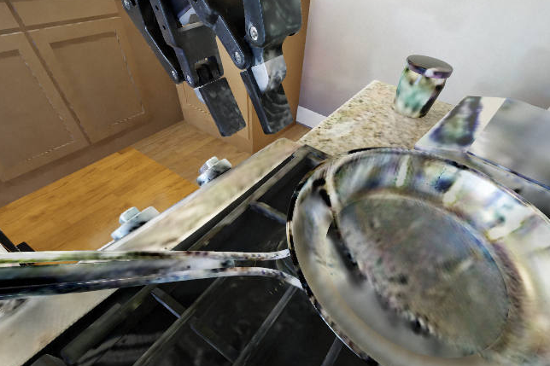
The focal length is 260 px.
Query: For my lab report, what is the width of the small cylindrical container in centimetres? Roughly is fine. Use a full sentence.
Result: The width of the small cylindrical container is 8 centimeters.
